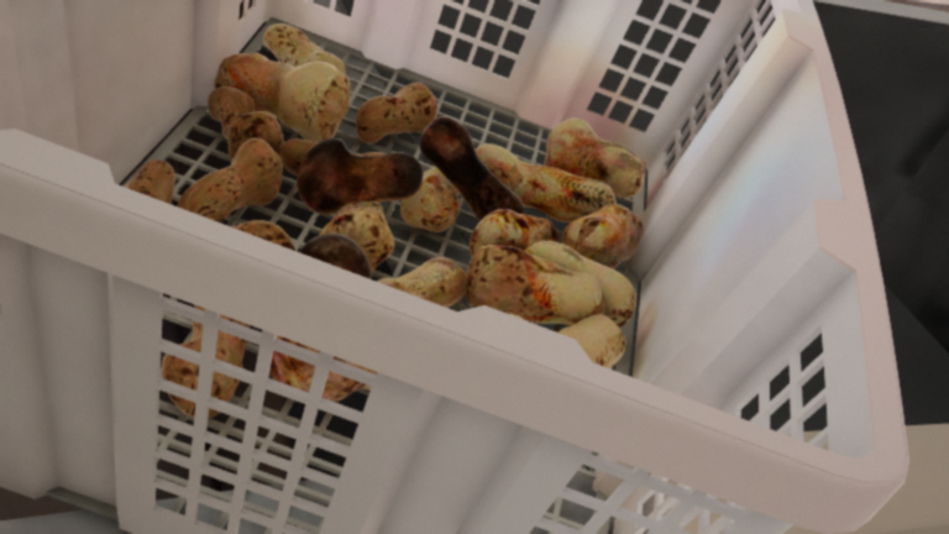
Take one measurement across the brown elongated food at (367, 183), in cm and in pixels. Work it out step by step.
Actual span ≈ 6.0 cm
Endpoints: (299, 169), (414, 194)
Span in the image = √((414 - 299)² + (194 - 169)²) = 118 px
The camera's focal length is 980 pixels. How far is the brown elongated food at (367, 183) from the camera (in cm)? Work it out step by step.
Depth = focal length × actual span / span in the image = 980 × 6.0 / 118 = 49.8 cm
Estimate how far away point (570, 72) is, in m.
0.656
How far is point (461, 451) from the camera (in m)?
0.291
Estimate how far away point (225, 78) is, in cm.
56.1
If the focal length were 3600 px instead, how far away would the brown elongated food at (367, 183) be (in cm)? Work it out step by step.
Depth = focal length × actual span / span in the image = 3600 × 6.0 / 118 = 183.1 cm
